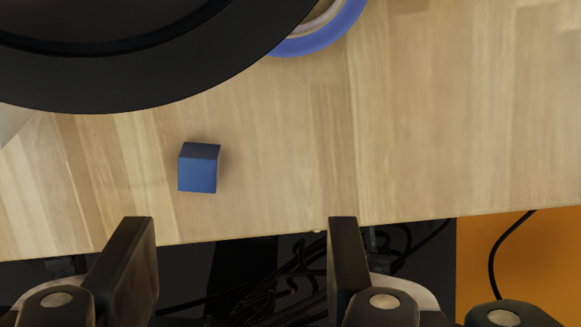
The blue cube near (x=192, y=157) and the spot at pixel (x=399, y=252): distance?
roughly 12.3 inches

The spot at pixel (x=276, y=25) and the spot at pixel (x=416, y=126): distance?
roughly 12.4 inches

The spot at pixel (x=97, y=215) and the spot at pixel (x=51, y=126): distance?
roughly 2.9 inches

